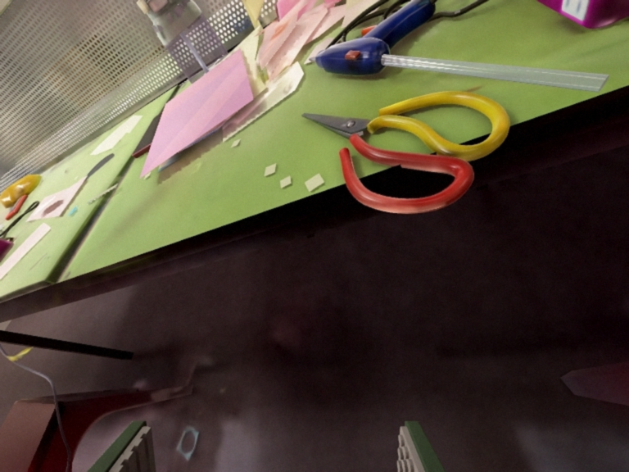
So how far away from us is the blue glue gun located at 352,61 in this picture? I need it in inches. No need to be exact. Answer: 10
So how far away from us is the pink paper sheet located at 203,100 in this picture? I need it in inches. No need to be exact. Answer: 17
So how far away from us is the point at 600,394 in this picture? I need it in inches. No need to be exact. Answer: 21
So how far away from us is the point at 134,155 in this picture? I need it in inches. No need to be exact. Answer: 20
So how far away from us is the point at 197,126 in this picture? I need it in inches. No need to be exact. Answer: 15
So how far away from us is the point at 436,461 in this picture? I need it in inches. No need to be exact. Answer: 3
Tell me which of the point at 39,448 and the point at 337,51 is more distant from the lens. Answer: point at 39,448
